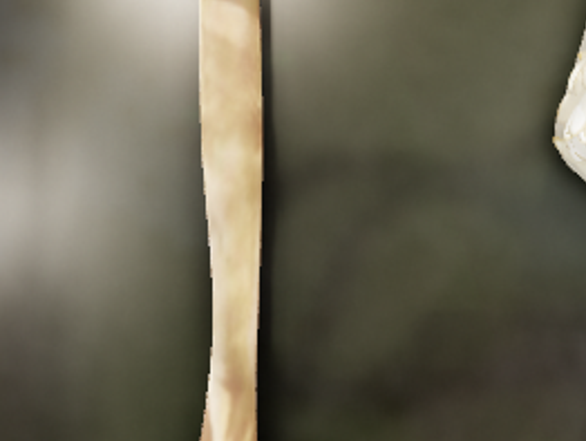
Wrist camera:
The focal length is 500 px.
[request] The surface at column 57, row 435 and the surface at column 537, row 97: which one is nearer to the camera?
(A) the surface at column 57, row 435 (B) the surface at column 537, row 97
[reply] A
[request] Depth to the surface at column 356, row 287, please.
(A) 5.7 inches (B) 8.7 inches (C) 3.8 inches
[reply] A
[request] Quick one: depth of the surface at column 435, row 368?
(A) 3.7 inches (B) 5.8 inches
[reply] B
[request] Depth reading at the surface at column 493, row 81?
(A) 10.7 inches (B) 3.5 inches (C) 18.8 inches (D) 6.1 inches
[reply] D
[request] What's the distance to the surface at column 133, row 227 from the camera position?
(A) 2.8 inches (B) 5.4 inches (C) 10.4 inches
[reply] B
